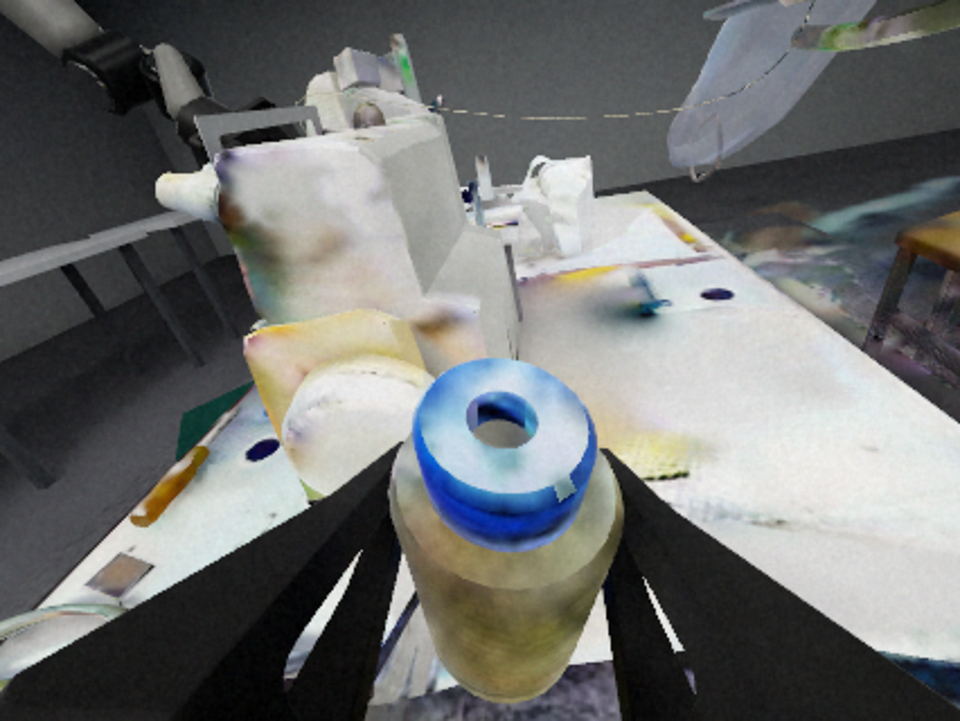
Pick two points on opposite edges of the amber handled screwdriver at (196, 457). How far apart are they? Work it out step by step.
Physical size ≈ 12.6 cm
Edges: (135, 526), (241, 407)
Apparent size = sqrt((241 - 135)^2 + (526 - 407)^2) = 159 px
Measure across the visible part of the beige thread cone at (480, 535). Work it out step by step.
Physical size ≈ 4.3 cm
Edges: (406, 560), (619, 490)
Apparent size = sqrt((619 - 406)^2 + (560 - 490)^2) = 224 px
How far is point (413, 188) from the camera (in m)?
0.24
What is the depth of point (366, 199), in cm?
21.5
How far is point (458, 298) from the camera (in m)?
0.25
